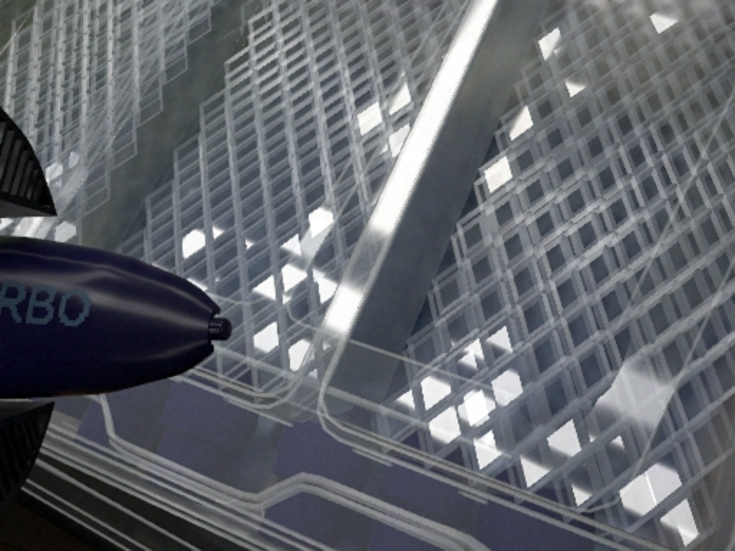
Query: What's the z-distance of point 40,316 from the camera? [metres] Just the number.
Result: 0.162
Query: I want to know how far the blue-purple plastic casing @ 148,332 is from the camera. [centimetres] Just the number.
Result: 16.3
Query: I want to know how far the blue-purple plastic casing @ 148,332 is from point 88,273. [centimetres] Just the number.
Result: 1.8
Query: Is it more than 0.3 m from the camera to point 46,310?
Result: no
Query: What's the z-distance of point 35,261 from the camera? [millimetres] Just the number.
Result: 167
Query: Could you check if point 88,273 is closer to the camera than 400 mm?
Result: yes
